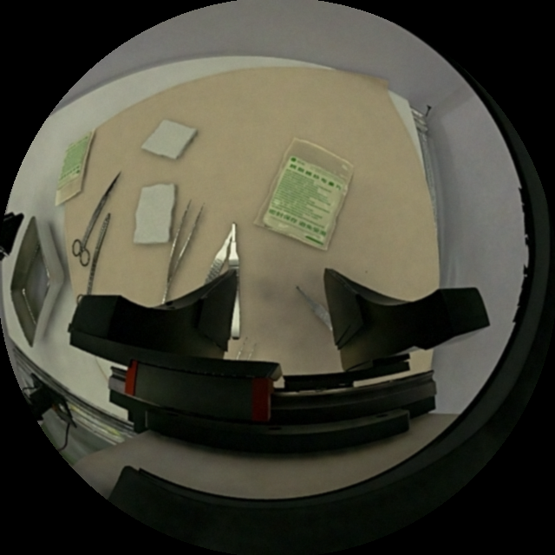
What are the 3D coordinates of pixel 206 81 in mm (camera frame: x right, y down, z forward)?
(-114, -316, 181)

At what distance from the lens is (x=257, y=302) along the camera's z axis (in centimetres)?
21.7

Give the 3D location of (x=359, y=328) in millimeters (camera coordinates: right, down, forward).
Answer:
(38, 24, 82)

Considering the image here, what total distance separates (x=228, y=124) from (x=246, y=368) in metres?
0.281

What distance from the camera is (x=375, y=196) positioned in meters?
0.224

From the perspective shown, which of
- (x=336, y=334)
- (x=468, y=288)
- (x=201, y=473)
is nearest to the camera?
(x=201, y=473)

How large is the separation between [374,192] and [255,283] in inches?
7.80

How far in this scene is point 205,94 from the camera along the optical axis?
18.5 centimetres

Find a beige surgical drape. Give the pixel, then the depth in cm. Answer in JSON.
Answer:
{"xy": [401, 225], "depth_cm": 23.1}

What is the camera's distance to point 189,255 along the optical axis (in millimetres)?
204

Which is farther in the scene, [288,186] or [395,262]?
[395,262]

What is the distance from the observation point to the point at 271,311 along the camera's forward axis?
8.65 inches

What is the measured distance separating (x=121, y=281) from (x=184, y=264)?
0.099 m

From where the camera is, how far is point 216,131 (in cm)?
19.4

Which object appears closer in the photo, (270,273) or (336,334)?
(336,334)

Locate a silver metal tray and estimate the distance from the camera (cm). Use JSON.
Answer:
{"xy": [59, 278], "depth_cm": 16.6}

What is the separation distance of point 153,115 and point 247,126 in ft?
0.524

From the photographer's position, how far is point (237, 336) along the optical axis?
0.216 meters

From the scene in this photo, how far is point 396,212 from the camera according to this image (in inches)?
9.02

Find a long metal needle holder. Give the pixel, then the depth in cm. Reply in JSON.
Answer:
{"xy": [104, 231], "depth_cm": 18.3}
